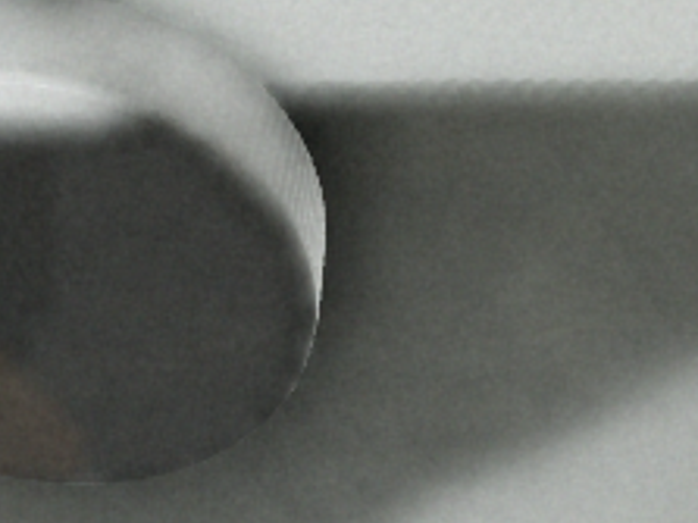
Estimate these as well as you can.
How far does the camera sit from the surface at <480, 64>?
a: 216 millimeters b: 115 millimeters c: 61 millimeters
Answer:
b
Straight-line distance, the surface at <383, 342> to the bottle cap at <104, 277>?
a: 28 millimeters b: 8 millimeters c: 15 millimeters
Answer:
a
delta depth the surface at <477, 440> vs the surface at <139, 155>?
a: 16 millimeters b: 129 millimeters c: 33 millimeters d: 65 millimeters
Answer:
c
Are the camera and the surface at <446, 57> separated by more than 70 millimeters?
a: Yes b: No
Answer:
a
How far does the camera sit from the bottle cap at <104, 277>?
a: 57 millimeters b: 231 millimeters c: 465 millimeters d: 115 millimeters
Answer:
d
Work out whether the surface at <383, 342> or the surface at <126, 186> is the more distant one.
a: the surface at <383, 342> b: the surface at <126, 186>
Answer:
a
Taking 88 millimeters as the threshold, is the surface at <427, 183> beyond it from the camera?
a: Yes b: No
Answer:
a
